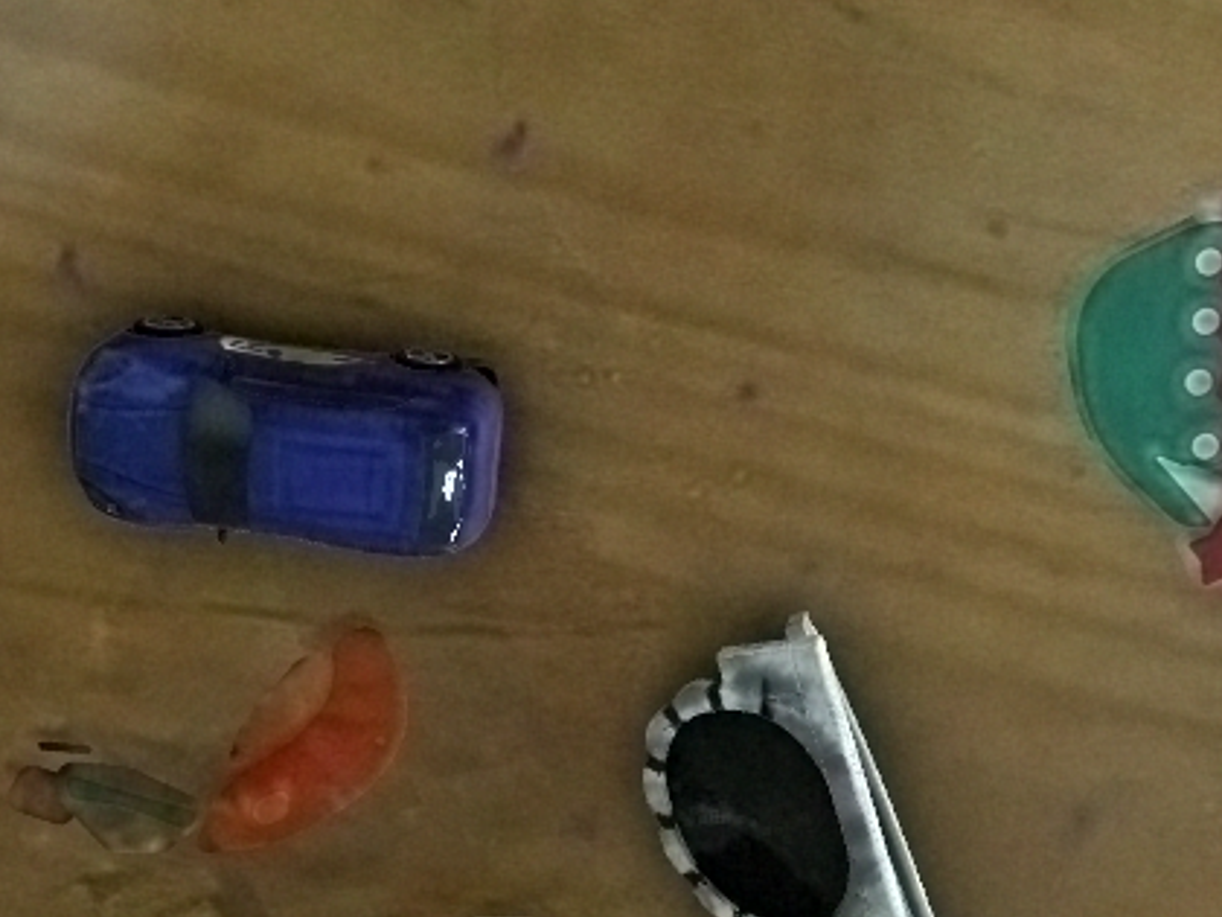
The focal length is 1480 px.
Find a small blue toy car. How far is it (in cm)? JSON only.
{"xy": [341, 461], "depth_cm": 22.8}
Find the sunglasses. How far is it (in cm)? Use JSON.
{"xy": [749, 810], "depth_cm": 24.8}
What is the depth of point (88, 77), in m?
0.24
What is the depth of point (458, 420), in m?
0.23
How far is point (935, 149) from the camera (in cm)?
24.0
